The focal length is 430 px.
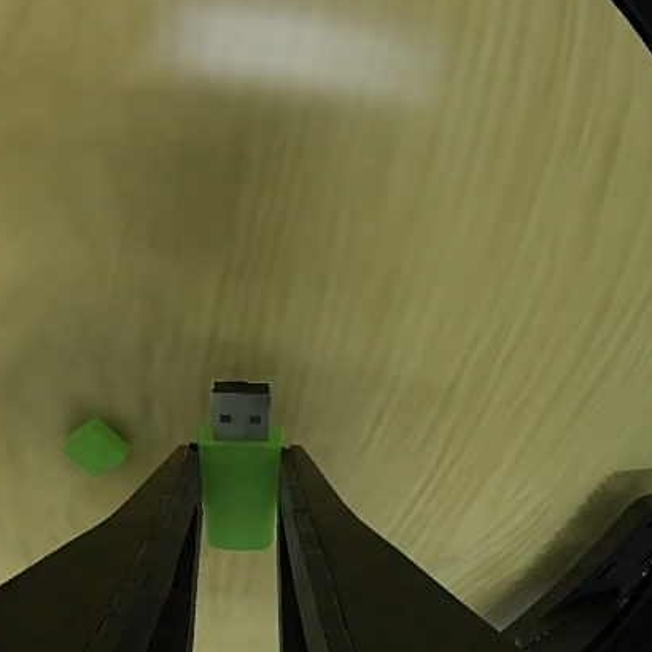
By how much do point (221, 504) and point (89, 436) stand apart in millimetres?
48

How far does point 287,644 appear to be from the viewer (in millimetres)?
68

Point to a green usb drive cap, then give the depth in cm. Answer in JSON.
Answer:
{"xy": [96, 439], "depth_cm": 11.2}

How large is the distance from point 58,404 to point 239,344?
6.2 cm

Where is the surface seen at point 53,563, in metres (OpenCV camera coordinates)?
(-0.033, 0.030, 0.041)

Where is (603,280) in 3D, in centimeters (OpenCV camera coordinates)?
(8.9, -1.4, 12.0)

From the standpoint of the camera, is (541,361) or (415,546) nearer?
(541,361)

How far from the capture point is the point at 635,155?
4.00 inches

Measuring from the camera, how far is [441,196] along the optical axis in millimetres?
101

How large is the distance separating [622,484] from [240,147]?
0.229 meters

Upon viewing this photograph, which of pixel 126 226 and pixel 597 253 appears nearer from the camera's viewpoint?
pixel 126 226

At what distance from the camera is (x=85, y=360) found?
108mm

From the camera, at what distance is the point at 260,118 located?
87 millimetres

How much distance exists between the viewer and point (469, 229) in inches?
4.18

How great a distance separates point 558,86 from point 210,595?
236 mm

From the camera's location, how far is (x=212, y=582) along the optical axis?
0.551 ft

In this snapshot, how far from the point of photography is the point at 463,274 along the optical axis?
112 mm

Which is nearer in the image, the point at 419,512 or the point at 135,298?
the point at 135,298
